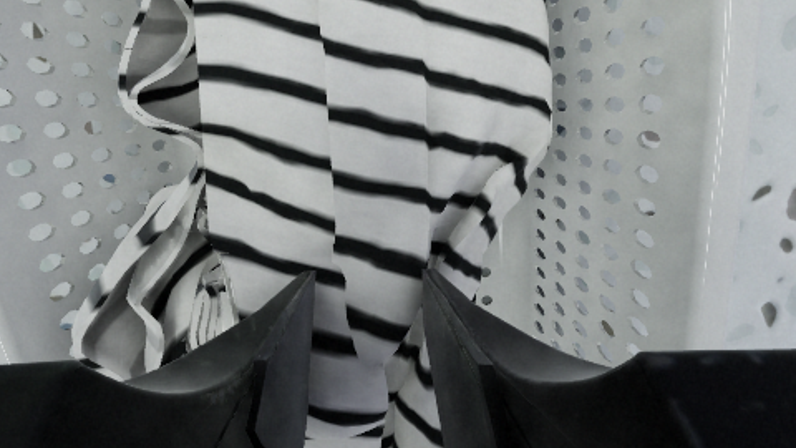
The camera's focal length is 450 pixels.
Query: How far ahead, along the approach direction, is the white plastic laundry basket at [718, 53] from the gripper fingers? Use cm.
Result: 2.5
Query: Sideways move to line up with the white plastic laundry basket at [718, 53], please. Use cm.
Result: 9.6 to the right
